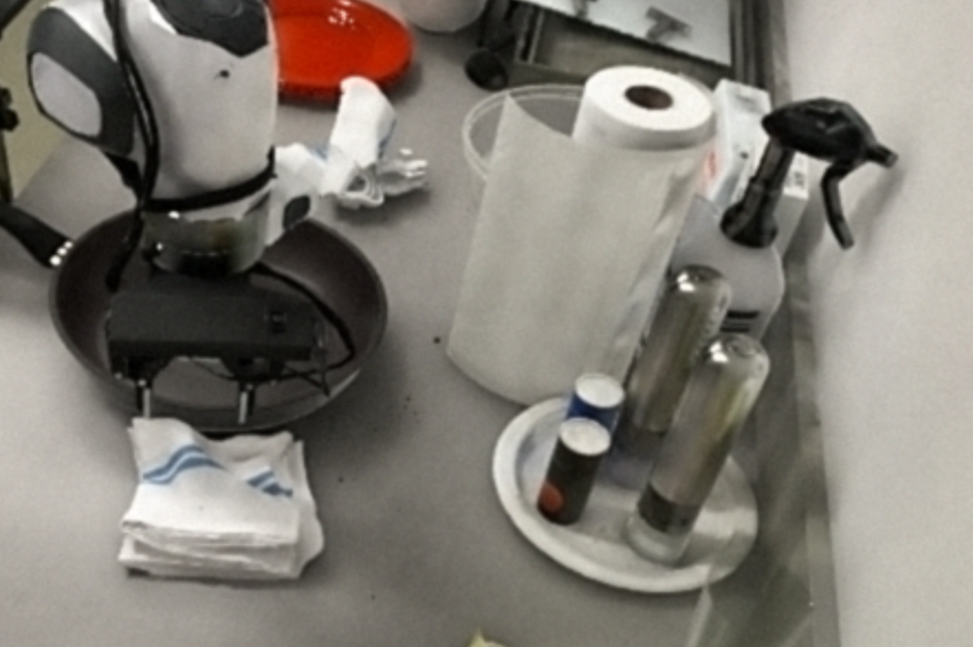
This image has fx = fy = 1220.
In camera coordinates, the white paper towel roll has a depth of 102.2 cm.
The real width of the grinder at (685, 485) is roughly 4.9 cm.
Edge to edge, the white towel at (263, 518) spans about 14.5 cm.
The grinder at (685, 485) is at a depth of 95.1 cm.
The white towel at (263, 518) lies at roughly 95.8 cm from the camera.
